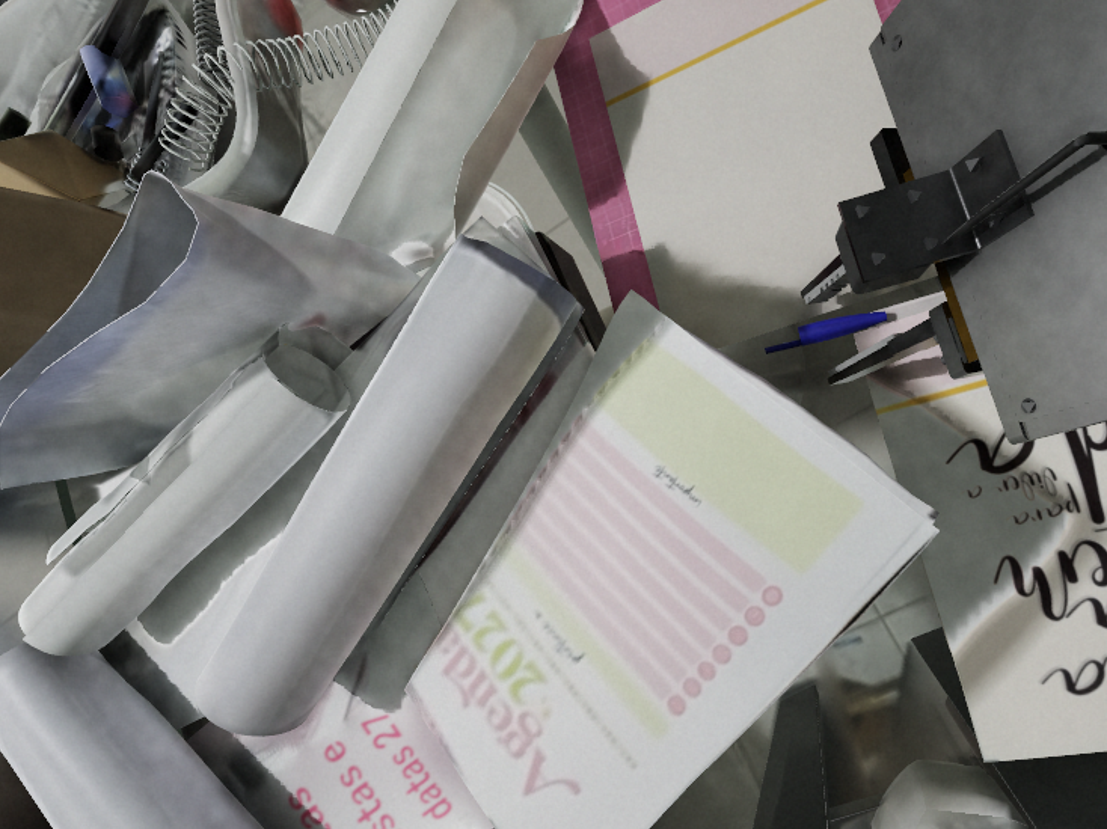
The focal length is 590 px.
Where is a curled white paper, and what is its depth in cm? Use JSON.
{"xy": [435, 174], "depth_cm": 37.7}
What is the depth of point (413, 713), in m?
0.28
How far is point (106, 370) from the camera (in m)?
0.25
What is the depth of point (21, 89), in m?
0.49
